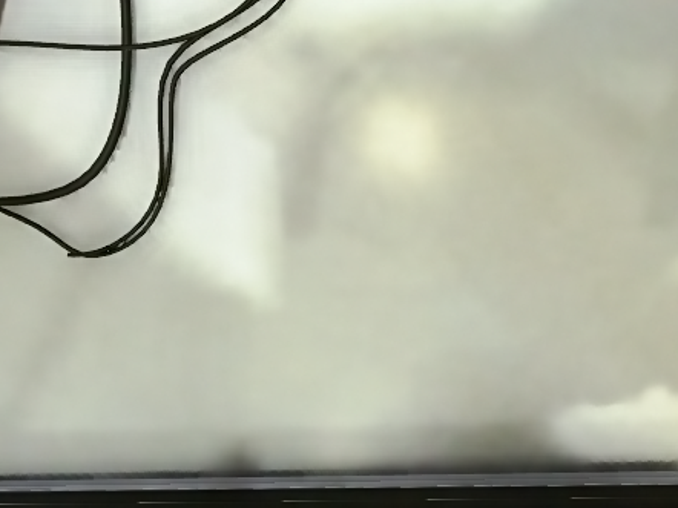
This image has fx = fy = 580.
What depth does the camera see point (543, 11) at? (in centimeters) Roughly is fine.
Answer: 13
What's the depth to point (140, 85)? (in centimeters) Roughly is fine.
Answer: 15
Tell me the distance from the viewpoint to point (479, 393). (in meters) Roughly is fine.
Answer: 0.17
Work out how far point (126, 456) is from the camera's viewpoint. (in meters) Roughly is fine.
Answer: 0.19
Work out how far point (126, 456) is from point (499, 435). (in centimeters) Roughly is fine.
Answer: 11
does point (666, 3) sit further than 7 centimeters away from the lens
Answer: Yes
